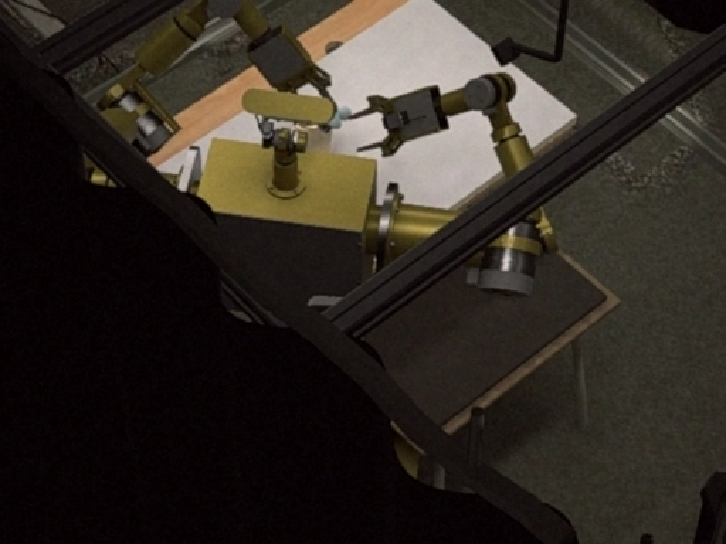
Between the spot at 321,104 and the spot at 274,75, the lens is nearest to the spot at 321,104.
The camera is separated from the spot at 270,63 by thirteen feet.
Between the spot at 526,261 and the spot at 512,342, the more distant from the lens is the spot at 512,342.
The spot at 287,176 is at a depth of twelve feet.
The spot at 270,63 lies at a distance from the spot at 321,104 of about two feet.
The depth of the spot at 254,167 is twelve feet.
